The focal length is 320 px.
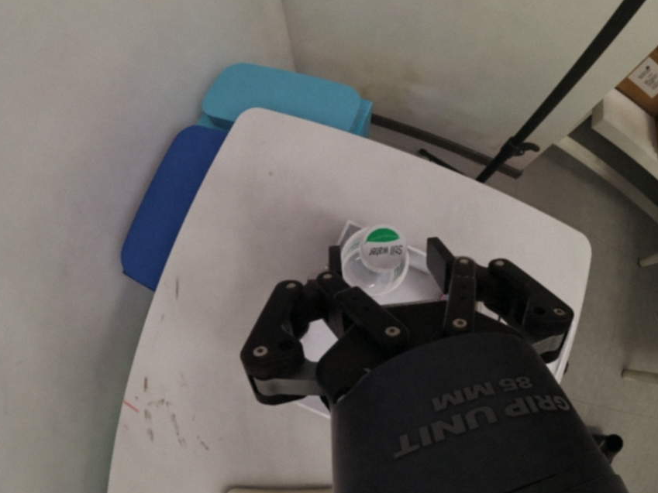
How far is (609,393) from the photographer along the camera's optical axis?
2.551 ft

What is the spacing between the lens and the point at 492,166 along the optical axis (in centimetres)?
54.0

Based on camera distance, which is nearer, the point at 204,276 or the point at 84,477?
the point at 204,276

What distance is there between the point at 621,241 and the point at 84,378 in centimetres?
172.2

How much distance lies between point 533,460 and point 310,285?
0.438 ft

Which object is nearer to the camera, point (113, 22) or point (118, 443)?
point (113, 22)

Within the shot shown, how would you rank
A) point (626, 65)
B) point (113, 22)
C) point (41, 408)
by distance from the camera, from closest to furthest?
point (113, 22), point (41, 408), point (626, 65)

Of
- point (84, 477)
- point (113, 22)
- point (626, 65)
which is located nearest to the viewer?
point (113, 22)

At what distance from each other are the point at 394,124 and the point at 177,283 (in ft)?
2.743

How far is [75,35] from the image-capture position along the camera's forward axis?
0.231 m

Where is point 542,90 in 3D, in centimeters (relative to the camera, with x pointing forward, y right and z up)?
(56.5, 49.9, 37.3)

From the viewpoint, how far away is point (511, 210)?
398 millimetres

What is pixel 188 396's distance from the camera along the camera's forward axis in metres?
0.372

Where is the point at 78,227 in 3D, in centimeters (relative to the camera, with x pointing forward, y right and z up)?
(36.7, -37.0, 3.0)

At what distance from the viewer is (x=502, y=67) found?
0.569 metres

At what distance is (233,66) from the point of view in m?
0.520

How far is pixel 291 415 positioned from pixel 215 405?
4.07 inches

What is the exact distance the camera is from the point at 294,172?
0.424 metres

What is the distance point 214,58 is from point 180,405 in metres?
0.601

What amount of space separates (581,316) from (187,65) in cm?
132.9

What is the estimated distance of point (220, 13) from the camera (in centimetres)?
45.5

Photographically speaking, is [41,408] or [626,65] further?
[626,65]

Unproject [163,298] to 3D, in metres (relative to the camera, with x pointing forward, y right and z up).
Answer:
(0.400, -0.233, -0.072)
